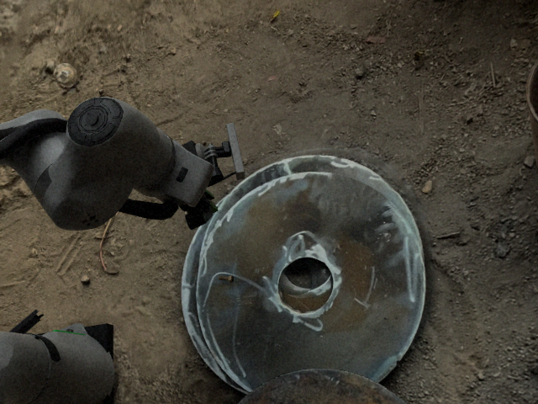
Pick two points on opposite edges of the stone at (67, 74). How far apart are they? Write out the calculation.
Real span ≈ 4.9 cm
Edges: (55, 69), (76, 79)
Apparent span = sqrt((76 - 55)^2 + (79 - 69)^2) = 23 px
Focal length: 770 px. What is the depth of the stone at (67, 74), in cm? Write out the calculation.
Depth = focal length * real span / apparent span = 770 * 4.9 / 23 = 164.0 cm
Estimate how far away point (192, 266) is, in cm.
131.6
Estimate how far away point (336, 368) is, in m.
1.168
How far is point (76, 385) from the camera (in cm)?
124.7
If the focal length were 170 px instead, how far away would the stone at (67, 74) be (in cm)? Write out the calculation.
Depth = focal length * real span / apparent span = 170 * 4.9 / 23 = 36.2 cm
